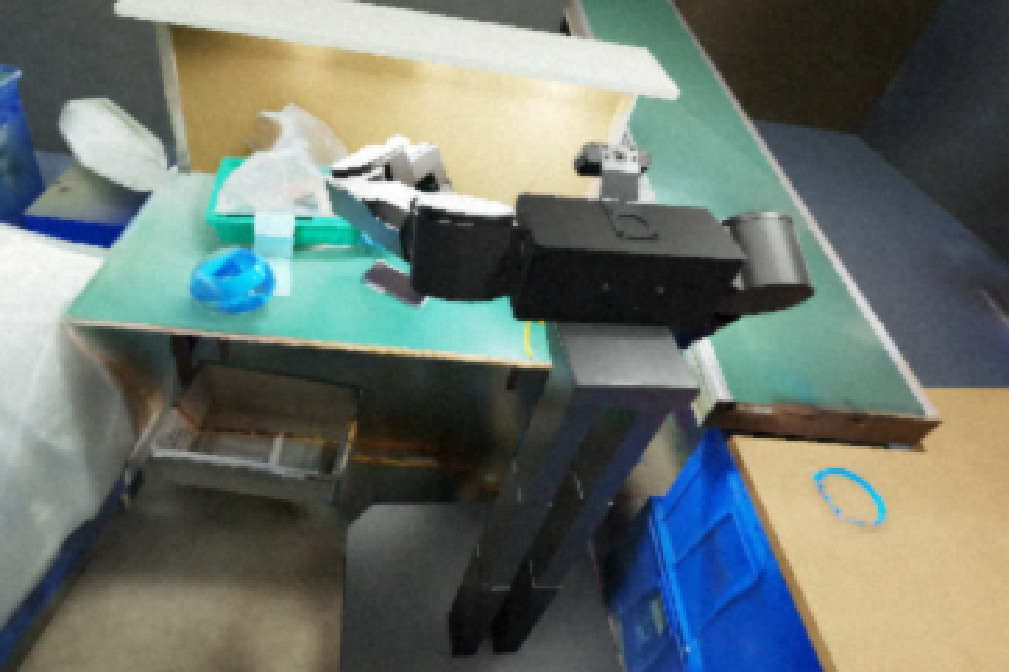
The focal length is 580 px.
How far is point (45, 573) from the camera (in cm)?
127.1
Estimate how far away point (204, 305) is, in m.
1.158
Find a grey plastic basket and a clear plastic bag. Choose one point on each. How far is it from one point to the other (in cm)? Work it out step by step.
Grey plastic basket: pixel (277, 458), depth ≈ 161.0 cm
Clear plastic bag: pixel (274, 168), depth ≈ 137.9 cm
Gap across the image ≈ 77.5 cm
Depth gap = 161.0 - 137.9 = 23.1 cm
Total distance = sqrt(gap across the image^2 + depth gap^2) = sqrt(77.5^2 + 23.1^2) = 80.9 cm
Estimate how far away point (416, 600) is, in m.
1.295
